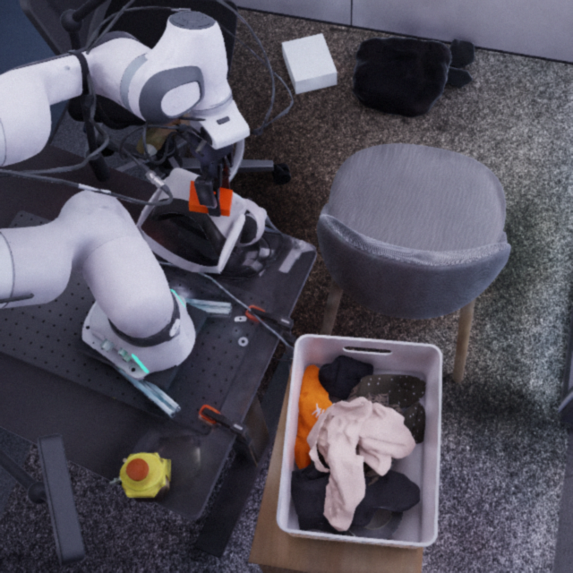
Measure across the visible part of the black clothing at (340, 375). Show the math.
True size: about 9.3 cm
Edges: (325, 390), (358, 359)
Size in the image = sqrt((358 - 325)^2 + (390 - 359)^2) = 45 px
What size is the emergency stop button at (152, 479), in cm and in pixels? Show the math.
True size: about 10.1 cm
Edges: (124, 463), (169, 490)
Size in the image = sqrt((169 - 124)^2 + (490 - 463)^2) = 52 px
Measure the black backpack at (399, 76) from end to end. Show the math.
True size: about 44.6 cm
Edges: (353, 75), (472, 79)
Size in the image = sqrt((472 - 353)^2 + (79 - 75)^2) = 119 px
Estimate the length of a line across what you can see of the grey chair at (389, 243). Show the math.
True size: about 44.0 cm
Edges: (318, 218), (493, 280)
Size in the image = sqrt((493 - 318)^2 + (280 - 218)^2) = 186 px
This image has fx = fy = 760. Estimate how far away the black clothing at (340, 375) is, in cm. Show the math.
Depth = focal length * true size / size in the image = 760 * 9.3 / 45 = 157.1 cm
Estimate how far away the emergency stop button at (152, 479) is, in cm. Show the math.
Depth = focal length * true size / size in the image = 760 * 10.1 / 52 = 147.6 cm
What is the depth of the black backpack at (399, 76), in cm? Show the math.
Depth = focal length * true size / size in the image = 760 * 44.6 / 119 = 284.8 cm
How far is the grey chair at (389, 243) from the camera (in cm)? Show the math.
Depth = focal length * true size / size in the image = 760 * 44.0 / 186 = 179.8 cm
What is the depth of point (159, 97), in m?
1.081
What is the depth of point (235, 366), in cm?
149.6
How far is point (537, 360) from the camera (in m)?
2.335
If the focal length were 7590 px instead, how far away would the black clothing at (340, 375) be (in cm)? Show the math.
Depth = focal length * true size / size in the image = 7590 * 9.3 / 45 = 1568.6 cm
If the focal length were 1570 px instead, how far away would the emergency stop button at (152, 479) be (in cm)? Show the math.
Depth = focal length * true size / size in the image = 1570 * 10.1 / 52 = 304.9 cm
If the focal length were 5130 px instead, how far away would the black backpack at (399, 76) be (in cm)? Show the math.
Depth = focal length * true size / size in the image = 5130 * 44.6 / 119 = 1922.7 cm
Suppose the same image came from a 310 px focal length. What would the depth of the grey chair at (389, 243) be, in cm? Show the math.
Depth = focal length * true size / size in the image = 310 * 44.0 / 186 = 73.3 cm
